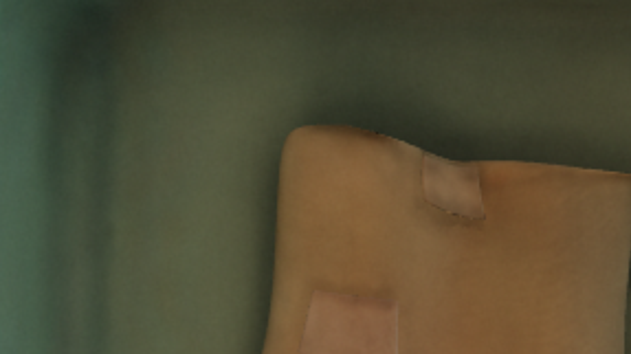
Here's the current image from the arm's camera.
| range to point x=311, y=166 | 0.30 metres |
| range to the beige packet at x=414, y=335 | 0.30 metres |
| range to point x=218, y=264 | 0.32 metres |
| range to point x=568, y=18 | 0.33 metres |
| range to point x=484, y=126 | 0.32 metres |
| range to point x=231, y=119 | 0.32 metres |
